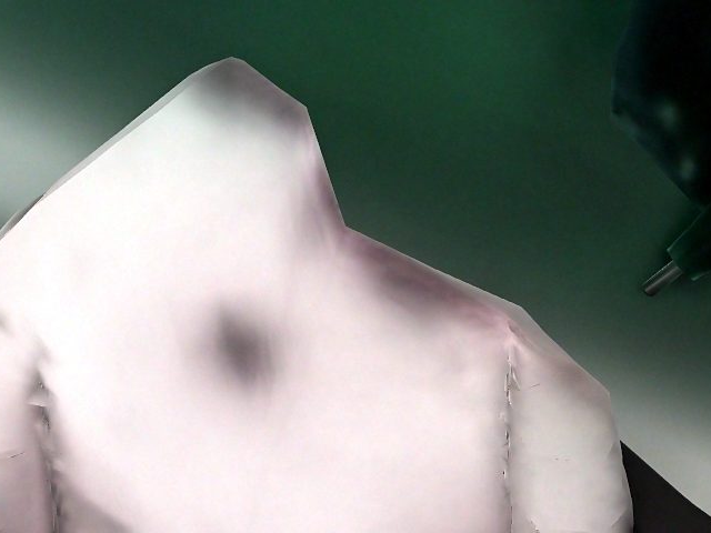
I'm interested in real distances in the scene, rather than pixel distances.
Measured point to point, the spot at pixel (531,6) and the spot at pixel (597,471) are 13 centimeters apart.
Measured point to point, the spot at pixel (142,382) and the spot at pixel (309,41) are 11 centimeters apart.
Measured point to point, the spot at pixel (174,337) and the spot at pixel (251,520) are 2 centimeters apart.
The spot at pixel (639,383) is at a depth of 21 centimeters.
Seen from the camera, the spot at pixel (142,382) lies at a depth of 10 centimeters.
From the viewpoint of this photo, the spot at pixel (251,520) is 10 centimeters away.
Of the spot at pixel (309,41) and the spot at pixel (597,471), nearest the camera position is the spot at pixel (597,471).
